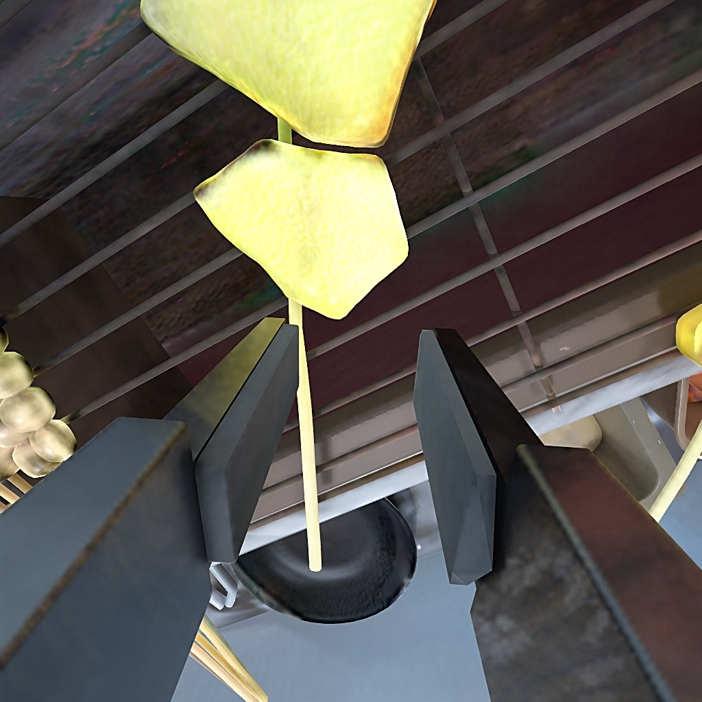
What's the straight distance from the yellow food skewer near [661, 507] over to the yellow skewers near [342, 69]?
~17.1 cm.
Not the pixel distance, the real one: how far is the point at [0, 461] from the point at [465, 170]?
~30.2 cm.
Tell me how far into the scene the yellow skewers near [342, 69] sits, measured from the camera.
~8.7 cm.
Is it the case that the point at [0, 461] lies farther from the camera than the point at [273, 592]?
Nope.
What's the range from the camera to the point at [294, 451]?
~16.2 cm.
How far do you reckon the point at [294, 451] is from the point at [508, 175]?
~13.0 cm.
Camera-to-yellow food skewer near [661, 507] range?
~13.3 cm.
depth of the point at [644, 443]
~29.8 cm.
